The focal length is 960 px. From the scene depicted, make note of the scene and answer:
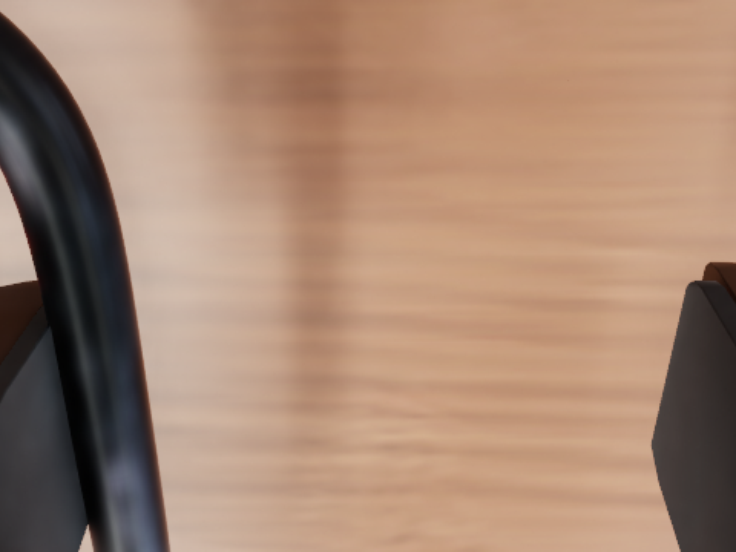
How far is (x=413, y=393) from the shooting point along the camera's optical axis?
13.5 cm

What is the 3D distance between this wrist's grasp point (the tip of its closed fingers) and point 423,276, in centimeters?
3.5

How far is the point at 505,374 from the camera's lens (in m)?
0.13

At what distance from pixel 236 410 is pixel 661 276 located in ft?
0.20

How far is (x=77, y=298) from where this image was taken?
0.07 metres

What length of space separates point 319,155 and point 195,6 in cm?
2.2

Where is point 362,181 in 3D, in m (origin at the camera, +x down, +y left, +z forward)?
(-0.012, 0.001, 0.118)

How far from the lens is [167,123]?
0.376 ft

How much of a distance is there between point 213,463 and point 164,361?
19mm

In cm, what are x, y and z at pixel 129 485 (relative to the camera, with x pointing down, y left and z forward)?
(1.9, 2.1, 8.5)

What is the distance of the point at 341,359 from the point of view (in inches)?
5.19

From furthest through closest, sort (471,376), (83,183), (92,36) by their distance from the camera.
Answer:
1. (471,376)
2. (92,36)
3. (83,183)

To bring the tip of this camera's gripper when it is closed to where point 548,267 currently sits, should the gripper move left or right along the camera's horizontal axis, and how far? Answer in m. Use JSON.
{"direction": "right", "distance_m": 0.022}

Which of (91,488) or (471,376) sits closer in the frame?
(91,488)

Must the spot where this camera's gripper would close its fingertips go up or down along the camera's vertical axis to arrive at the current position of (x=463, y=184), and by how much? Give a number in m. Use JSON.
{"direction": "up", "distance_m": 0.019}

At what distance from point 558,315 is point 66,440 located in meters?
0.07

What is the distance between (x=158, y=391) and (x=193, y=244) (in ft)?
0.08

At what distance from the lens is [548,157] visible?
116 millimetres

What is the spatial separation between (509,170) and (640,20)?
0.90 inches

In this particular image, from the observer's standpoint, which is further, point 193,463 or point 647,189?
point 193,463

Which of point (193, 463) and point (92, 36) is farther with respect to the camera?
point (193, 463)

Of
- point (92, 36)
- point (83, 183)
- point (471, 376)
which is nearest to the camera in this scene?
point (83, 183)

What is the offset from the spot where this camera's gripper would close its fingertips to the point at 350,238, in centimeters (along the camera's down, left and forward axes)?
(-1.2, 0.4, 3.1)

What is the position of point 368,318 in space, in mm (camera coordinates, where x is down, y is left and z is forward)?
(6, 0, 128)

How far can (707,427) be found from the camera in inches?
3.12

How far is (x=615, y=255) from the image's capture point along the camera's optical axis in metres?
0.12

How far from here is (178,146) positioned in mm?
116
